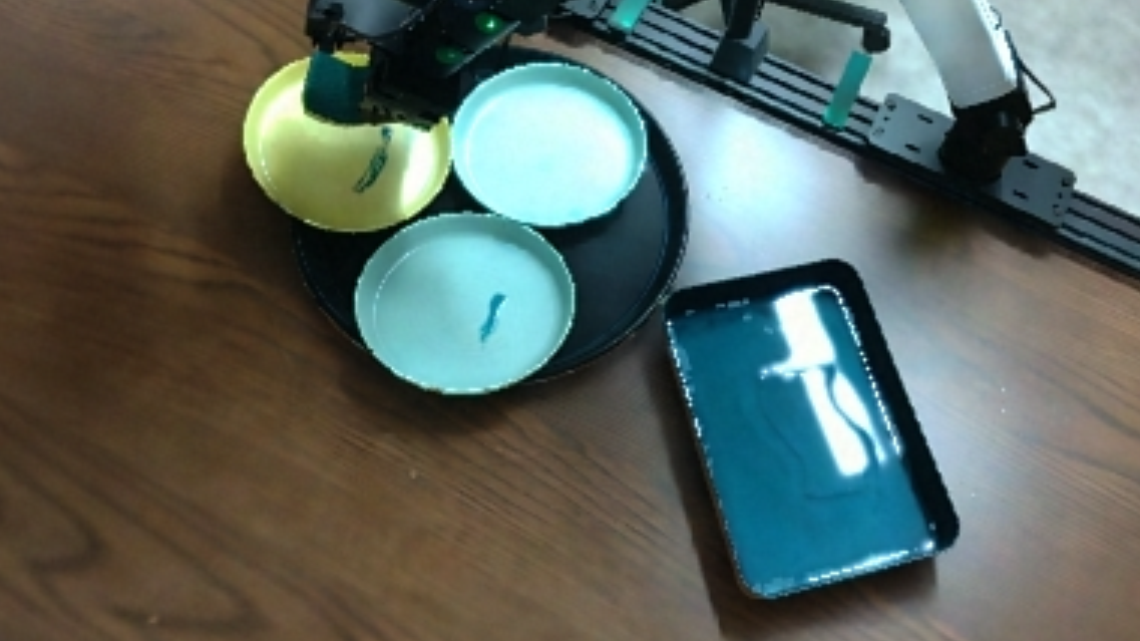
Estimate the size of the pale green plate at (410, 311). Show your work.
True size ≈ 18.6 cm
Edge pixels: (354, 303), (574, 303)
Apparent size = 574 - 354 = 220 px
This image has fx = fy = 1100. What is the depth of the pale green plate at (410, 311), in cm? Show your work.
Depth = focal length × true size / apparent size = 1100 × 18.6 / 220 = 93.0 cm
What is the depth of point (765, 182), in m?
1.068
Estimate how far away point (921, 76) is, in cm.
211.9
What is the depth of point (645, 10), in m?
1.141
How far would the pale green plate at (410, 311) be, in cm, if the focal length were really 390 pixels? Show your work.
Depth = focal length × true size / apparent size = 390 × 18.6 / 220 = 33.0 cm
